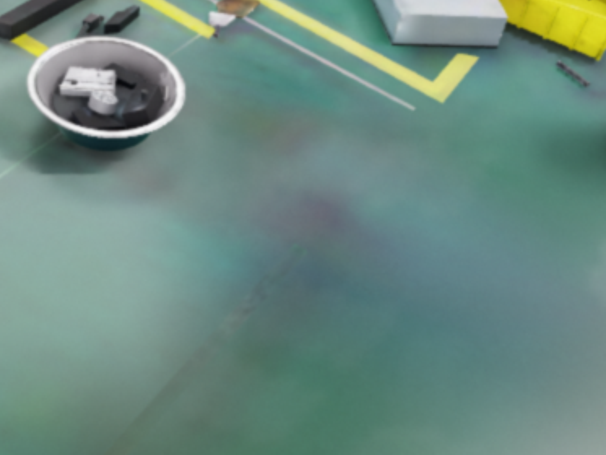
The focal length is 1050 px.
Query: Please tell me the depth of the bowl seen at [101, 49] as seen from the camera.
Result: approximately 44.8 in
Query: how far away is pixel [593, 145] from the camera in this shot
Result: approximately 49.3 in
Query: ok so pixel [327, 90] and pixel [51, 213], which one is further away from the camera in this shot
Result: pixel [327, 90]
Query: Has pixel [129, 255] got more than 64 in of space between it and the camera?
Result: no
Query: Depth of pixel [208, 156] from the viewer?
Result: approximately 44.0 in
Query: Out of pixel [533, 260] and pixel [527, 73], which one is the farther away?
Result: pixel [527, 73]
